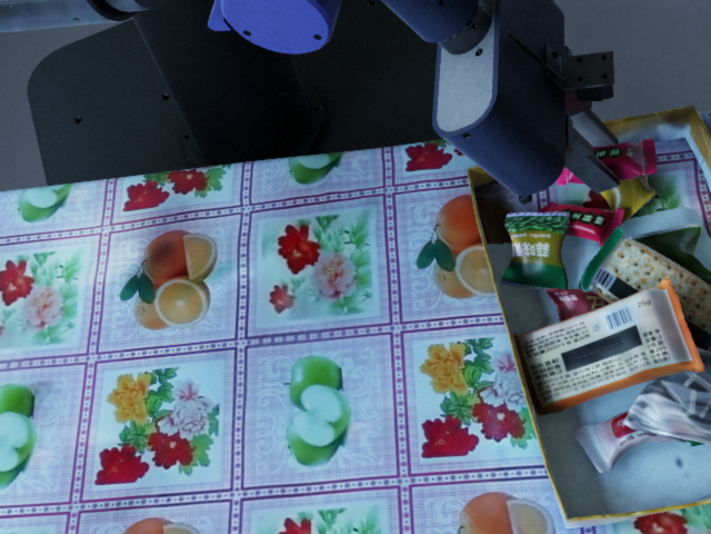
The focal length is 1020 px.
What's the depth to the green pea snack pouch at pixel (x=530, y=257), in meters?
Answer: approx. 0.791m
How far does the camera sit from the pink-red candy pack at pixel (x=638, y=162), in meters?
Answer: approx. 0.747m
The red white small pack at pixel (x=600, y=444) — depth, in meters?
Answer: approx. 0.714m
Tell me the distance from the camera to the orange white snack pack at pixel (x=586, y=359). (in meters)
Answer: approx. 0.720m
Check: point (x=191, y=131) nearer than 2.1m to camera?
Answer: yes
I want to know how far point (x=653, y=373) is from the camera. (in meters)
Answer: approx. 0.695m
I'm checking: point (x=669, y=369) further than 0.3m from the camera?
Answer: yes
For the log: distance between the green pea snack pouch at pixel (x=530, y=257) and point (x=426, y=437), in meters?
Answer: approx. 0.161m
